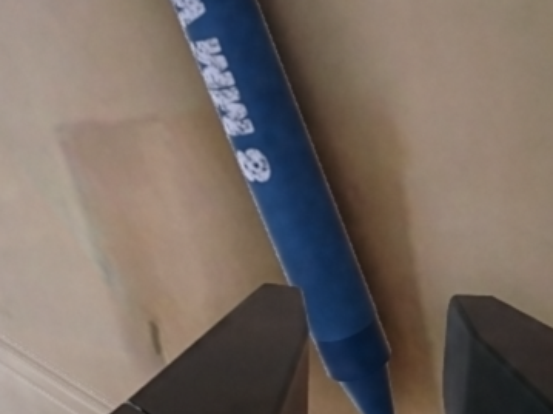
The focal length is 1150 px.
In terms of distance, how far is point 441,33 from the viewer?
11.7 cm

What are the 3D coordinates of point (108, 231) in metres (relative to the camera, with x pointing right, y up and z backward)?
(-0.021, -0.003, -0.147)

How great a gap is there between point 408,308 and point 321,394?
0.064 ft

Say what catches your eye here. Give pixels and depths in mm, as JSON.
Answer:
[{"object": "blue crayon", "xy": [217, 10], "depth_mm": 116}]

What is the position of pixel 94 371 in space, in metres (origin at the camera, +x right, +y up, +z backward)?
(-0.025, -0.023, -0.160)

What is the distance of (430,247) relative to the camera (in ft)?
0.426

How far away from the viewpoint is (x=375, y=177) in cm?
12.8

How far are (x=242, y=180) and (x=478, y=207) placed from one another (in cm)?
2.8

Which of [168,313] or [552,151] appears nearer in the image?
[552,151]

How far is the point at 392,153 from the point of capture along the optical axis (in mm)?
126

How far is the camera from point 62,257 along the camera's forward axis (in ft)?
0.499

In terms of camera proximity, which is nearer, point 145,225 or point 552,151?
point 552,151

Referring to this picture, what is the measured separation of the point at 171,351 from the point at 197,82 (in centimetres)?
4.0

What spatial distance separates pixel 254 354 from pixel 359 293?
44mm

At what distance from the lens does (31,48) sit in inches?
5.41

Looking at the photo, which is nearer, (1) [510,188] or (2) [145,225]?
(1) [510,188]

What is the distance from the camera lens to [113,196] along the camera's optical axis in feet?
0.472

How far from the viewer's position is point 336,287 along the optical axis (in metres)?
0.128
